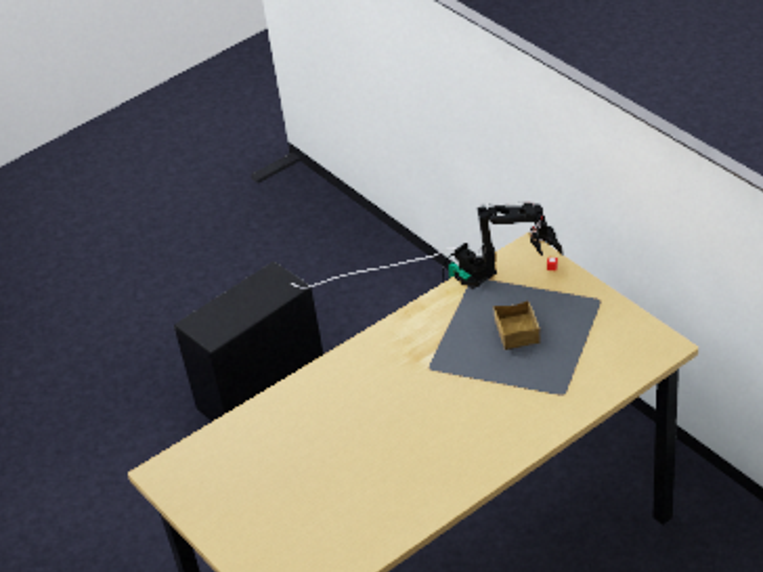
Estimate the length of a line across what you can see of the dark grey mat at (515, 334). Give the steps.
Real span: about 38.6 cm
Edge pixels: (450, 322), (582, 347)
Span in the image = sqrt((582 - 450)^2 + (347 - 322)^2) = 134 px
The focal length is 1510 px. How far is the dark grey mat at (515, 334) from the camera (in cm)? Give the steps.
Distance from the camera = focal length * real span / span in the image = 1510 * 38.6 / 134 = 435.0 cm
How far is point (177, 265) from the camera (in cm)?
566.4
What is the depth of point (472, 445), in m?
3.929
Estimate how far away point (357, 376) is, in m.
4.137
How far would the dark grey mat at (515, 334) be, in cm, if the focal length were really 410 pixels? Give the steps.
Distance from the camera = focal length * real span / span in the image = 410 * 38.6 / 134 = 118.1 cm
